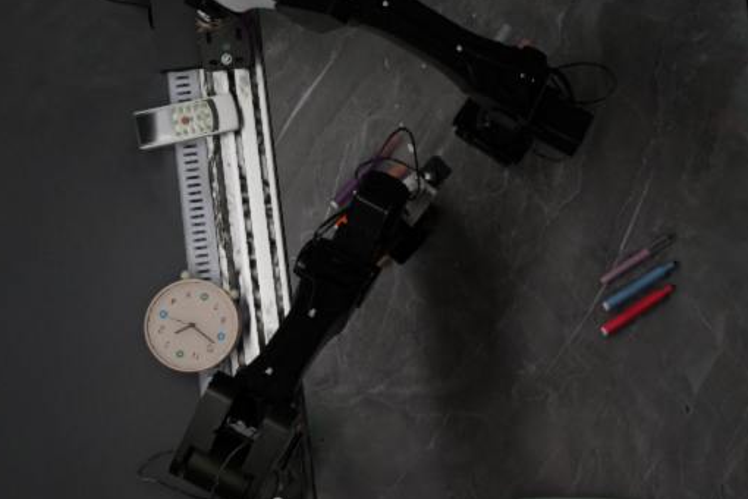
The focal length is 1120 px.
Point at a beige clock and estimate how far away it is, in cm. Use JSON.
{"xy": [184, 341], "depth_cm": 149.3}
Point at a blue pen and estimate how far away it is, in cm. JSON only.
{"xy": [610, 303], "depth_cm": 157.3}
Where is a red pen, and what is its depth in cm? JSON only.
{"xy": [629, 316], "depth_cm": 157.4}
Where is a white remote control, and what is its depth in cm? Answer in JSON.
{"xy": [165, 118], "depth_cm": 153.9}
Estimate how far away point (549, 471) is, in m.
1.555
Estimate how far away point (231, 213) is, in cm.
155.4
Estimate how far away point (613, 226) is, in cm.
160.1
